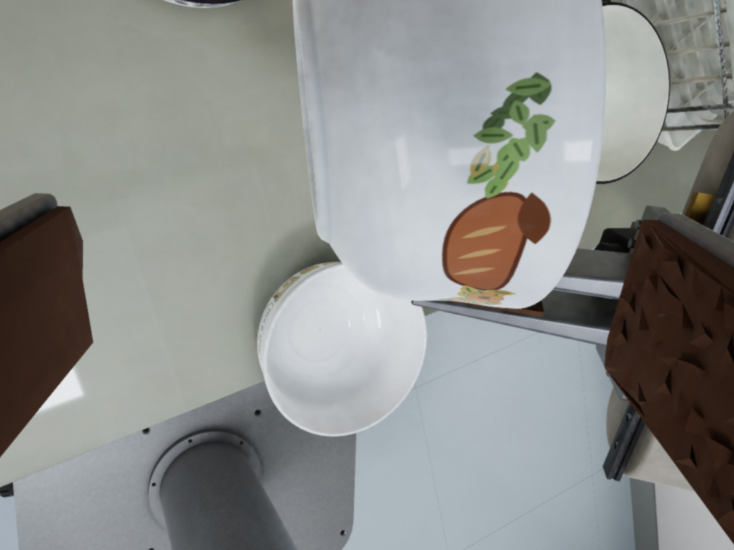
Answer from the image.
To point right at the white bowl located at x=334, y=380, I need to shift 0.7 cm left and 25.4 cm down.
To point right at the point at x=453, y=308, I need to shift 4.1 cm right and 6.1 cm down.
To point right at the point at x=8, y=456, I need to shift 24.6 cm left and 25.6 cm down.
